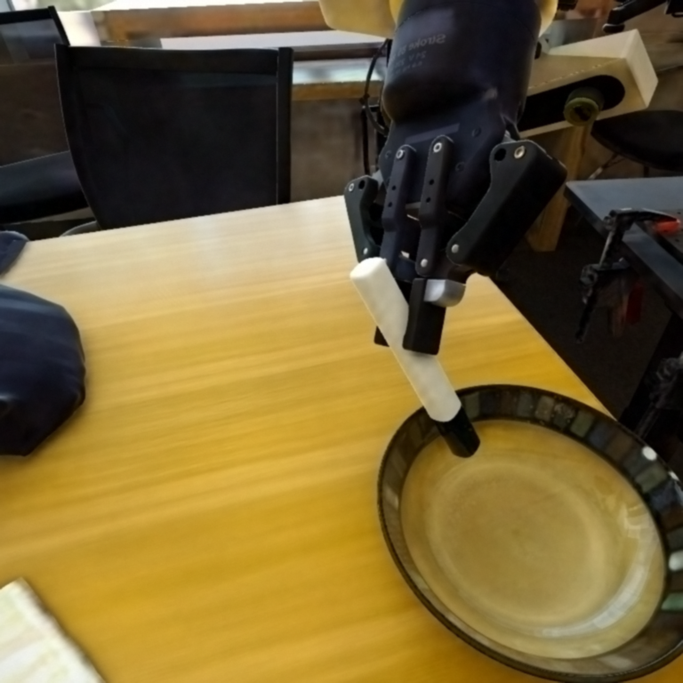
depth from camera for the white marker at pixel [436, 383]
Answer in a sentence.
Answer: The camera is separated from the white marker at pixel [436, 383] by 26.2 centimeters.
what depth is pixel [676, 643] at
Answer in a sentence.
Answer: Pixel [676, 643] sits 24.4 centimeters from the camera.
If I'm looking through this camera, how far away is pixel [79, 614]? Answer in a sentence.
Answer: Measured from the camera, pixel [79, 614] is 32.1 centimeters away.
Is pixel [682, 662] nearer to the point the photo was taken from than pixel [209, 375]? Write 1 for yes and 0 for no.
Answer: 1
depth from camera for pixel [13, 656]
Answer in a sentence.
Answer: Judging by eye, pixel [13, 656] is 29.4 centimeters from the camera.
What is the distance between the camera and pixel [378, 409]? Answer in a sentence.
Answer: From the lens, pixel [378, 409] is about 44.7 centimeters away.
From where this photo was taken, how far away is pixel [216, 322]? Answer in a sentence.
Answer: Measured from the camera, pixel [216, 322] is 55.3 centimeters away.
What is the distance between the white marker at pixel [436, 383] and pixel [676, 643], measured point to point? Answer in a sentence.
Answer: The distance separating the white marker at pixel [436, 383] and pixel [676, 643] is roughly 18.0 centimeters.
